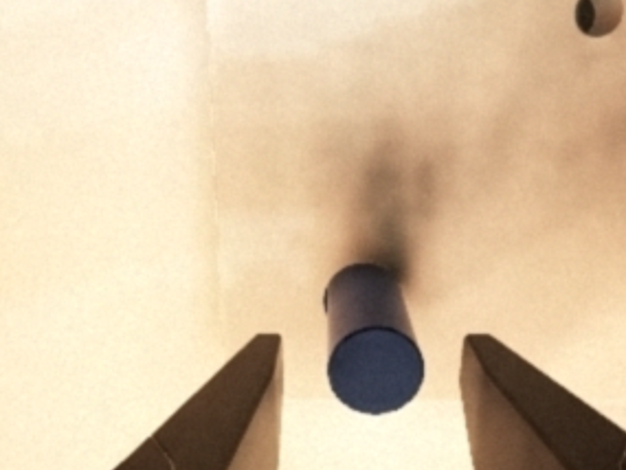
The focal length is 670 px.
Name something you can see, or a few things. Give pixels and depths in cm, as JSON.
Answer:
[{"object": "small blue cylinder", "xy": [363, 381], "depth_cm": 10.9}]

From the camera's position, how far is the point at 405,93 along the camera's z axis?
0.13 meters

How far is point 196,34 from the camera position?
14.4 cm

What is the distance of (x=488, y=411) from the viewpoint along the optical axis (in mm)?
92

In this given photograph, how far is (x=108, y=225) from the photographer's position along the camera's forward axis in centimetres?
15.4

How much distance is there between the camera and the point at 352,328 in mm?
109

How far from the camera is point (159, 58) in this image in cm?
14.5

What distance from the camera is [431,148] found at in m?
0.14

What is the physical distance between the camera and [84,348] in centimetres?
16.2
